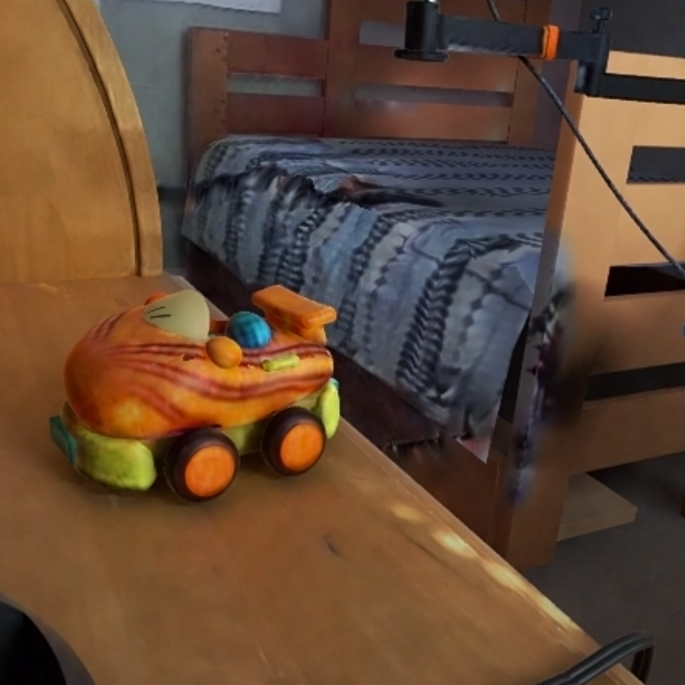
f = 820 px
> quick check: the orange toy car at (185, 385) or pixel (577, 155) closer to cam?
orange toy car at (185, 385)
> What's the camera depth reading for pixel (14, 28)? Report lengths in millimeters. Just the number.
528
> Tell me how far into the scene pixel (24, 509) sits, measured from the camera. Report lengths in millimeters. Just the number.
308
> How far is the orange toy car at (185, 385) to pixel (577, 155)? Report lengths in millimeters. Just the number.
1090
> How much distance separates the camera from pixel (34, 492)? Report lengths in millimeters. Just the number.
320
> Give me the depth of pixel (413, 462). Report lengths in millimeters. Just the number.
1748
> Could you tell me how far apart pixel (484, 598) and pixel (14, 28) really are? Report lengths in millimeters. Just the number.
458
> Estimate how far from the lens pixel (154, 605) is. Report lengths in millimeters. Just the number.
260
